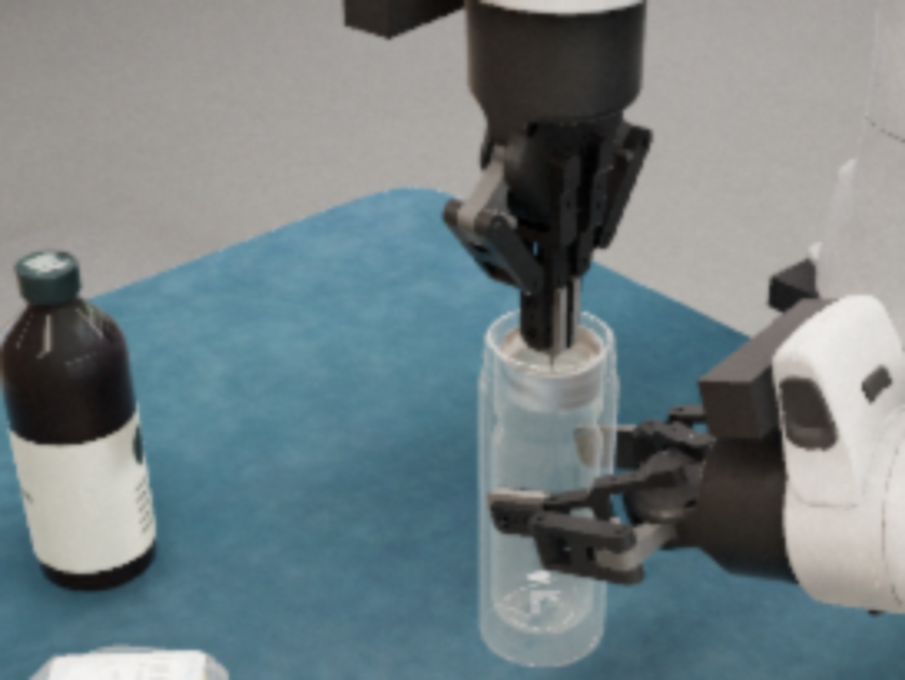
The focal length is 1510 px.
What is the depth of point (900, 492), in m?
0.598
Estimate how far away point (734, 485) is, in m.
0.651
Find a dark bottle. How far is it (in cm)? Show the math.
Pixel: (61, 409)
Edges: (13, 455), (142, 433)
Apparent span = sqrt((142 - 13)^2 + (455 - 433)^2) = 131 px
Physical span ≈ 6.4 cm
Depth = focal length * physical span / apparent span = 1510 * 6.4 / 131 = 73.8 cm
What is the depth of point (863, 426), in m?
0.610
